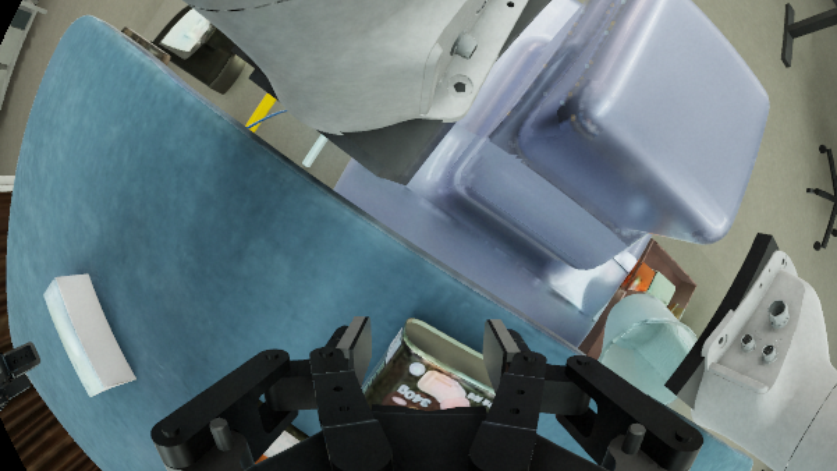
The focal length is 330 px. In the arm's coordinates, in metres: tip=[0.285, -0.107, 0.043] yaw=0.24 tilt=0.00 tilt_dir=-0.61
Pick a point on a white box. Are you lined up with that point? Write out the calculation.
White box: pixel (95, 336)
Where the gripper would land: (427, 285)
Gap right in the picture ≈ -0.365 m
Gap up in the picture ≈ -0.082 m
Picture right, in the arm's axes = (cos(yaw), sin(yaw)) = (cos(0.24), sin(0.24)) = (0.971, 0.238)
Picture up, in the arm's axes = (-sin(yaw), cos(yaw)) = (-0.238, 0.971)
Move = gap right × picture right + gap up × picture up = -0.365 × (0.971, 0.238) + (-0.082) × (-0.238, 0.971) = (-0.335, -0.166) m
New position = tip + move = (0.285, -0.107) + (-0.335, -0.166) = (-0.050, -0.273) m
Distance to move = √((-0.335)² + (-0.166)²) = 0.374 m
Lined up (within 0.02 m)? 0.374 ≥ 0.02, so no
